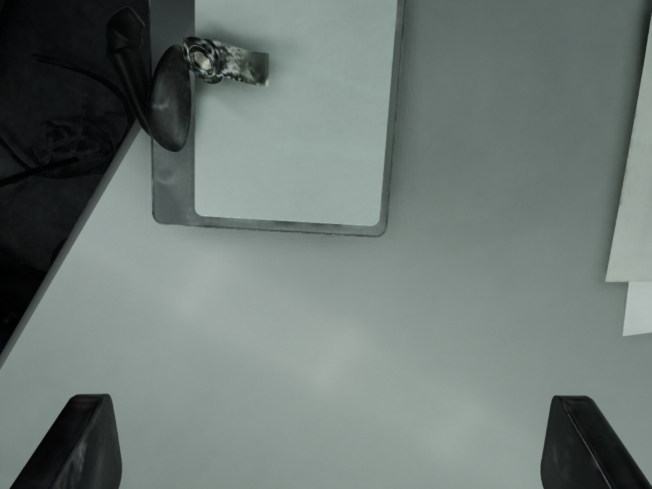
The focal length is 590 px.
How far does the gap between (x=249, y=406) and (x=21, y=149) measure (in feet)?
2.881

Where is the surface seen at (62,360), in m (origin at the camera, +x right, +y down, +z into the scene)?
(-0.092, 0.041, 0.208)

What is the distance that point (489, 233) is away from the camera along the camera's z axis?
0.617ft

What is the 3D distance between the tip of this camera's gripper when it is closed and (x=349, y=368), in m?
0.079

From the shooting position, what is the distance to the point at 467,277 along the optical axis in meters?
0.194

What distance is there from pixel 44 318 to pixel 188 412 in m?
0.060

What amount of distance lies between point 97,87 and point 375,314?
83.2 cm

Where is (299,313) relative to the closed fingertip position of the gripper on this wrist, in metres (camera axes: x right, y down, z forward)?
(-0.009, -0.010, 0.070)

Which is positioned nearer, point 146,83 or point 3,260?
point 146,83

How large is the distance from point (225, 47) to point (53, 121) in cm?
84.9

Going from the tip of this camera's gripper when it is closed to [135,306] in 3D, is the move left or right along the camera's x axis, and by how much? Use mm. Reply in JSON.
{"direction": "left", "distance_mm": 64}

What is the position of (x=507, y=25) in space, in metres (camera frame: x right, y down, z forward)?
(0.051, -0.061, 0.166)

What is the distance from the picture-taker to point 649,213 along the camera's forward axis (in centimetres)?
18.2

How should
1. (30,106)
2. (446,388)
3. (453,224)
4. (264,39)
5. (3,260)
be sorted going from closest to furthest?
(264,39) → (453,224) → (446,388) → (30,106) → (3,260)

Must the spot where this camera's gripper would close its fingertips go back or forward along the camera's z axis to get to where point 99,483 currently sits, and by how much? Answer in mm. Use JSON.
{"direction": "back", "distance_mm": 22}

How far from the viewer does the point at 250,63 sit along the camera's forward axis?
0.497ft

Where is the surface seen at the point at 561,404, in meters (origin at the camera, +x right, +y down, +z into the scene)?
(0.043, 0.029, 0.109)

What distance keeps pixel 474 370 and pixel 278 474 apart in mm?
84

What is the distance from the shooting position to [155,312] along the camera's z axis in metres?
0.200

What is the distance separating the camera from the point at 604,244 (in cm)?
18.9

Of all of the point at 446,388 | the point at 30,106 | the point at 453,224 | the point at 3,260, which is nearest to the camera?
the point at 453,224

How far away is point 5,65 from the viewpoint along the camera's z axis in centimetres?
89.1

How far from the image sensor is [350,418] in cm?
21.5

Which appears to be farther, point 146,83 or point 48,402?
point 48,402

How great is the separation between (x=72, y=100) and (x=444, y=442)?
865 mm

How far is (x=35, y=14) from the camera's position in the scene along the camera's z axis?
0.864 metres

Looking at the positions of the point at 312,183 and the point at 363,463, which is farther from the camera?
the point at 363,463
